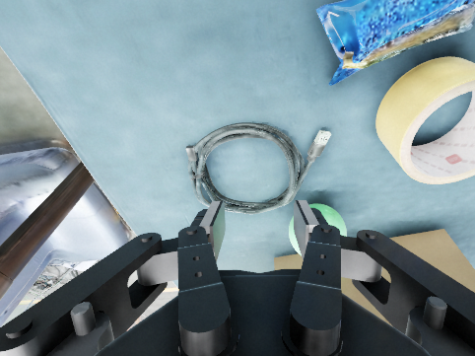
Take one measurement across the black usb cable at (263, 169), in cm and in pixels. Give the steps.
Real size ~ 12.3 cm
Edges: (188, 161), (306, 174)
Apparent size = sqrt((306 - 188)**2 + (174 - 161)**2) = 119 px
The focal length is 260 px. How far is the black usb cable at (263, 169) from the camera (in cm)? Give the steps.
Depth = focal length * real size / apparent size = 260 * 12.3 / 119 = 26.9 cm
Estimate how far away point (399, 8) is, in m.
0.16
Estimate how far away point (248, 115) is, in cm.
23.5
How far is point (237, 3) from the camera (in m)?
0.18
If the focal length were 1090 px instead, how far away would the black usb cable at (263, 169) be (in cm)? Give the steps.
Depth = focal length * real size / apparent size = 1090 * 12.3 / 119 = 112.7 cm
